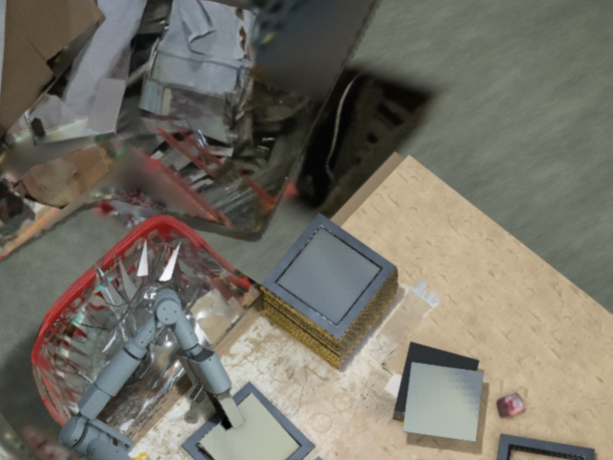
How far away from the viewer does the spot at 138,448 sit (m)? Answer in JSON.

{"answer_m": 4.52}

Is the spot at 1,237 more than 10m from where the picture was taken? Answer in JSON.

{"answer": false}

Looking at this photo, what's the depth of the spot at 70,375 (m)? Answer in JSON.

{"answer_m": 4.87}

